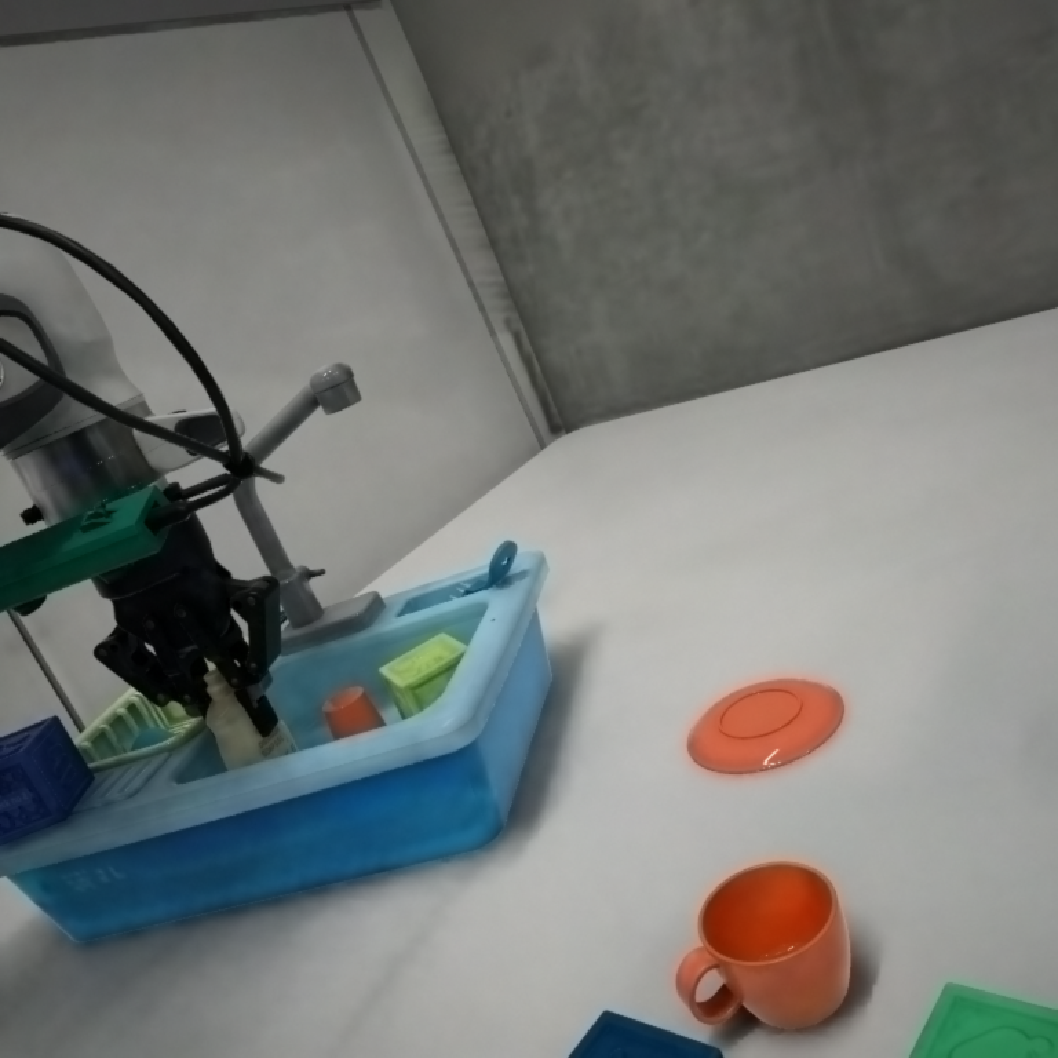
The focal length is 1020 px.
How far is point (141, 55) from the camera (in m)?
1.123
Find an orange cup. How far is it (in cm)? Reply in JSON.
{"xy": [769, 965], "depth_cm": 39.0}
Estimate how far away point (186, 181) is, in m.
1.147
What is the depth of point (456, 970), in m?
0.526
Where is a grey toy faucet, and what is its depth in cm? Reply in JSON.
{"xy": [332, 627], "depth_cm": 78.4}
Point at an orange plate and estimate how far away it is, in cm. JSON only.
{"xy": [728, 737], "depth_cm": 61.0}
